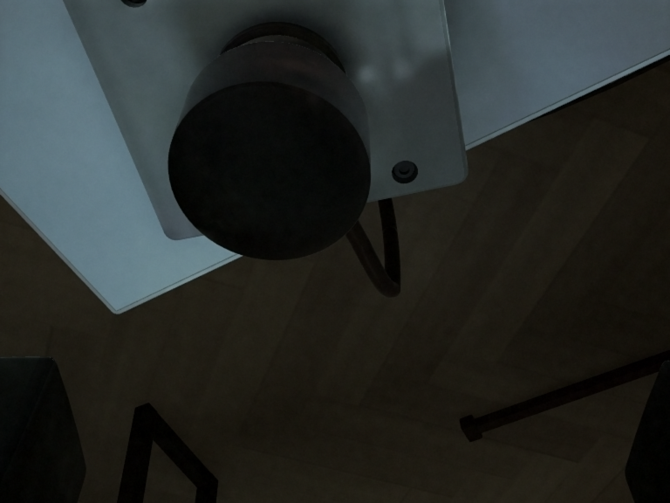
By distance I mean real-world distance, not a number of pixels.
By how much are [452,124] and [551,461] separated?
55.27 inches

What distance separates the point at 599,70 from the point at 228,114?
0.478ft

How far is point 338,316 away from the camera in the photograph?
4.046 feet

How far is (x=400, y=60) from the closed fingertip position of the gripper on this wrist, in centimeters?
9.0

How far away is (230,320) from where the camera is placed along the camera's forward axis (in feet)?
4.056

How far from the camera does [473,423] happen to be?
1.354m

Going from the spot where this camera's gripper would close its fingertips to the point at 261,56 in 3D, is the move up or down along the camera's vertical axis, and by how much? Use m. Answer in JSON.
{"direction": "up", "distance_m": 0.051}

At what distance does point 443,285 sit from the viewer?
47.09 inches

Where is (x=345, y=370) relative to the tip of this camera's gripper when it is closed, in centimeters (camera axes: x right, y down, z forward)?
(1.5, 19.3, 120.5)

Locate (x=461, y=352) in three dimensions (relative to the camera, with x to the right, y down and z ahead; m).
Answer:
(0.217, 0.173, 1.281)

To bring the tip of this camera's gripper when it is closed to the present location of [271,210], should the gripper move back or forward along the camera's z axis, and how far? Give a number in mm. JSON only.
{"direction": "forward", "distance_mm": 35}

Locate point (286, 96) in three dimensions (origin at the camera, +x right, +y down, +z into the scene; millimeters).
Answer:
(-8, -26, 125)

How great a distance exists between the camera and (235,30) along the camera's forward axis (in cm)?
16.3

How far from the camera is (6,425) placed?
7.7 cm

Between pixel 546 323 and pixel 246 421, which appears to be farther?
pixel 246 421

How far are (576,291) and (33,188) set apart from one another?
1.076 metres

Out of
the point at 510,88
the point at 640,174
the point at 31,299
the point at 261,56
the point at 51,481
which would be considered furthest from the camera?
the point at 31,299

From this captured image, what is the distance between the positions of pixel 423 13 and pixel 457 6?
0.061 meters

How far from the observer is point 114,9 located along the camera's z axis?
0.525ft

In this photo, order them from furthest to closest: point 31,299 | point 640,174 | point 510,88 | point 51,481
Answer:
1. point 31,299
2. point 640,174
3. point 510,88
4. point 51,481

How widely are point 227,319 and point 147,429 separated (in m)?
0.262

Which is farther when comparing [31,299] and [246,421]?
[246,421]

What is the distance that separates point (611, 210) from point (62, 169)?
39.56 inches

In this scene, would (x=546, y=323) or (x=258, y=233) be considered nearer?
(x=258, y=233)

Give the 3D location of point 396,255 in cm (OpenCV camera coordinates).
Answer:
(2.4, 0.2, 29.2)

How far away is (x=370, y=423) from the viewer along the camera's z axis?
1.385 meters

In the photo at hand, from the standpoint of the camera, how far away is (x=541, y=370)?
130.8 cm
